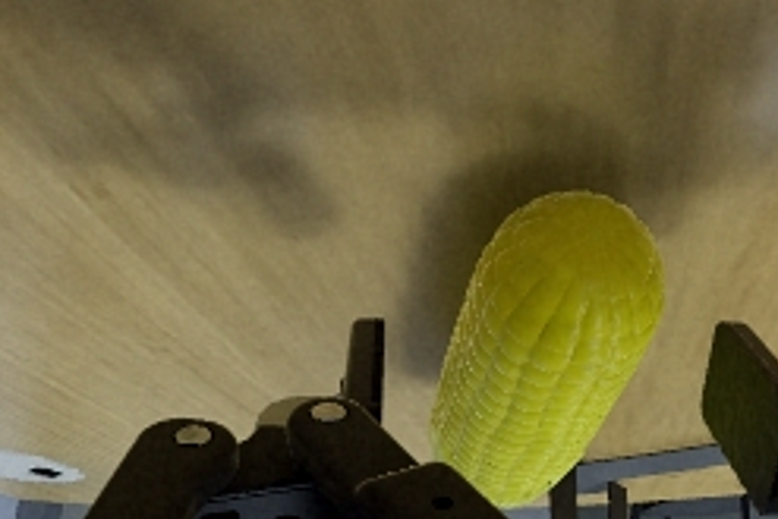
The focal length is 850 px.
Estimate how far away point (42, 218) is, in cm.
17.8
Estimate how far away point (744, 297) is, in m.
0.207
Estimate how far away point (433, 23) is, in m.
0.119
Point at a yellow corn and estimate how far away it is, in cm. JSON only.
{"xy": [568, 306], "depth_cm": 13.9}
